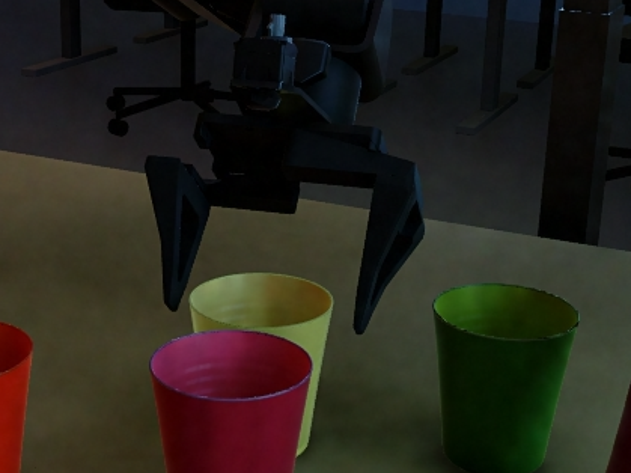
> Measure the straight-line distance from the pink plastic cup at (231, 470) to the green plastic cup at (482, 396).
A. 28.6 cm B. 14.5 cm
B. 14.5 cm
> The green plastic cup at (482, 396) — depth?
A. 43.4 cm B. 90.5 cm C. 62.6 cm
C. 62.6 cm
> Of the two, the spot at (85, 240) and the pink plastic cup at (231, 470), which is closest to the camera?
A. the spot at (85, 240) B. the pink plastic cup at (231, 470)
B. the pink plastic cup at (231, 470)
> how far the spot at (231, 201) from the spot at (606, 154)
A. 269.2 cm B. 573.3 cm C. 59.4 cm D. 126.4 cm
C. 59.4 cm
> camera to the spot at (231, 201) distance pls
A. 330.4 cm B. 69.7 cm C. 151.8 cm D. 32.0 cm
B. 69.7 cm
> Which one is less deep in the scene, the spot at (241, 83) or the spot at (83, 280)?
A. the spot at (83, 280) B. the spot at (241, 83)
B. the spot at (241, 83)
> How far away from the viewer does the spot at (348, 229) sit?
A. 56.4 cm B. 102.3 cm
B. 102.3 cm
> nearer the camera? the spot at (392, 350) or the spot at (606, 154)
A. the spot at (606, 154) B. the spot at (392, 350)
B. the spot at (392, 350)
